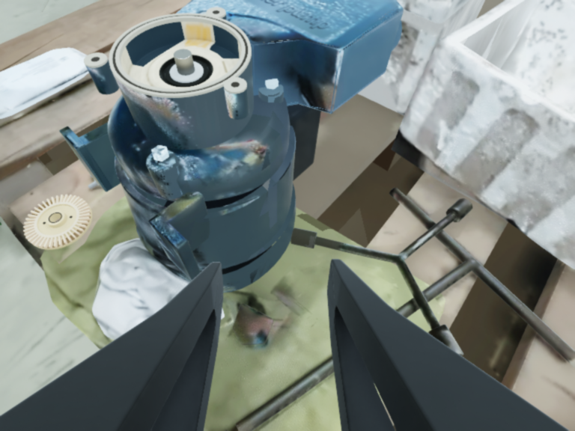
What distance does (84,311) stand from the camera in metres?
0.301

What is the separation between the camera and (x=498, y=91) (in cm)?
28.9

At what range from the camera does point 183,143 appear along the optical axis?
202mm

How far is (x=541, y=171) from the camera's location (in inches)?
11.93

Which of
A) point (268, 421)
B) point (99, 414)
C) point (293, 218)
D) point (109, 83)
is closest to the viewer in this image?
point (99, 414)

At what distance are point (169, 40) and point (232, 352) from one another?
0.757 feet

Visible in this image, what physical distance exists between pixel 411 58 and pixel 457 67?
0.310ft

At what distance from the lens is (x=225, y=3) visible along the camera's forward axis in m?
0.229

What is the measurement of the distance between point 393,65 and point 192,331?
0.405 m

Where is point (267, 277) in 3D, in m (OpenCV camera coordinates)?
(-0.018, 0.057, 0.317)

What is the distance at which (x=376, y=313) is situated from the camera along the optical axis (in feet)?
0.239

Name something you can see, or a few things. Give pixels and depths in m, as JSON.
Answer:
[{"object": "blue water pump", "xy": [191, 135], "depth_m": 0.197}, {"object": "cream impeller", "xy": [47, 233], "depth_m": 0.333}]

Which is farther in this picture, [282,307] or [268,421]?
[282,307]

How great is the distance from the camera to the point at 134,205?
24.1 cm

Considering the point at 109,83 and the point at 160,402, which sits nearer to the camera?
the point at 160,402

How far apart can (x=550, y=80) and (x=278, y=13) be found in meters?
0.352

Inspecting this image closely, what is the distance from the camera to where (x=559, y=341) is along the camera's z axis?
0.289m

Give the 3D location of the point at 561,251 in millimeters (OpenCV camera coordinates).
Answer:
(260, 34, 333)
